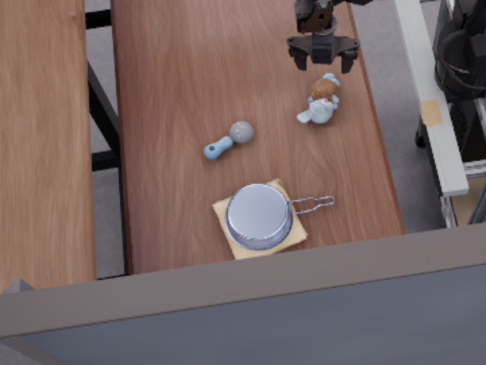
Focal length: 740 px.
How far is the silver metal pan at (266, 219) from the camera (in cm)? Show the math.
Real span ≈ 7.6 cm
Opposite edges: (272, 247), (282, 194)
Span in the image = sqrt((282 - 272)^2 + (247 - 194)^2) = 54 px
Distance = focal length * real span / span in the image = 740 * 7.6 / 54 = 104.1 cm
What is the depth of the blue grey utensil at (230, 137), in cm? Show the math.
Real span ≈ 8.1 cm
Opposite edges: (203, 151), (251, 127)
Span in the image = sqrt((251 - 203)^2 + (151 - 127)^2) = 54 px
Distance = focal length * real span / span in the image = 740 * 8.1 / 54 = 111.0 cm
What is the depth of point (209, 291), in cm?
79.5
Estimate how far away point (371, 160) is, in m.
1.12
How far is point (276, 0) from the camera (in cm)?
126.4
